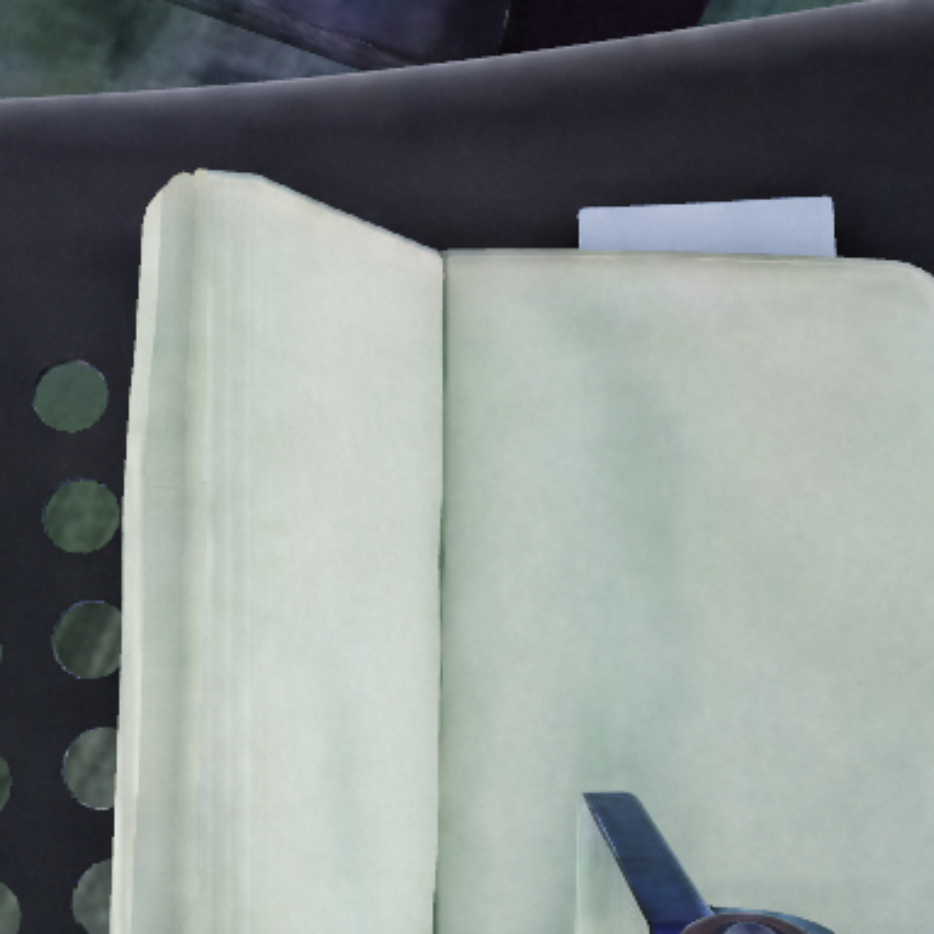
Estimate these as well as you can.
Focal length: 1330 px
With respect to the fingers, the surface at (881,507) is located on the right.
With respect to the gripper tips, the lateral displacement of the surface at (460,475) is 28 mm right.
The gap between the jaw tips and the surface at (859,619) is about 106 mm.
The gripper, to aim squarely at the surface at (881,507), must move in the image up.
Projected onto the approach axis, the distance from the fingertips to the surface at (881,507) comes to 58 mm.
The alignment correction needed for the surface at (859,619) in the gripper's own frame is 91 mm right and 16 mm up.
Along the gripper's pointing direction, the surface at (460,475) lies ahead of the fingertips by 62 mm.
